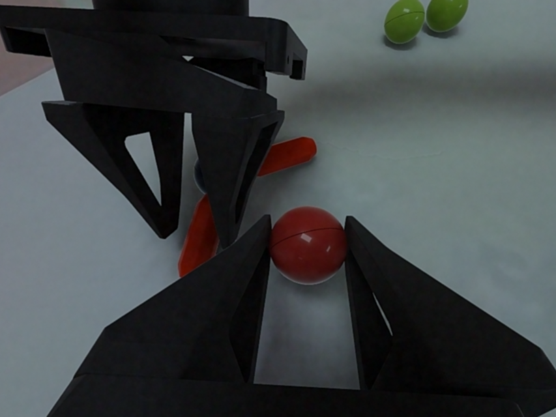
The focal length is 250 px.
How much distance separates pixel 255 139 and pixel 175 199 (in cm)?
7.9

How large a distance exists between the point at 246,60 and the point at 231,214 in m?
0.07

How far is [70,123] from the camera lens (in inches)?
3.88

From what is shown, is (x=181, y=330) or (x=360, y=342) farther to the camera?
(x=360, y=342)

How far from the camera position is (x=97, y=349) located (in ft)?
0.15

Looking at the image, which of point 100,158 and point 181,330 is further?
point 100,158

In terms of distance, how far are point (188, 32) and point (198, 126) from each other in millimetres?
27

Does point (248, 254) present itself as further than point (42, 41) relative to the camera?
No

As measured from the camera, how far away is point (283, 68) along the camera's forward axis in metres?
0.08

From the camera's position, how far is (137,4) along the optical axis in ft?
0.26

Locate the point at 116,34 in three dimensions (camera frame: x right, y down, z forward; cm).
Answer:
(-5.0, -5.4, 8.0)

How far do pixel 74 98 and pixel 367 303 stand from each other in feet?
0.42

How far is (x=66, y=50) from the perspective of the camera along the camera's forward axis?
8.6cm

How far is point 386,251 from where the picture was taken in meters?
0.07

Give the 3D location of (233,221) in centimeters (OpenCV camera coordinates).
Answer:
(-2.3, 0.7, 13.1)

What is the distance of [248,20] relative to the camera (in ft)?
0.24

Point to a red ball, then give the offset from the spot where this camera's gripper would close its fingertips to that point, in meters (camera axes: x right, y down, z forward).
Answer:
[310, 236], offset (-0.001, 0.003, -0.020)

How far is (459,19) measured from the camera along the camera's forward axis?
0.23m

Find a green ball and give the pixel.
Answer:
(410,17)
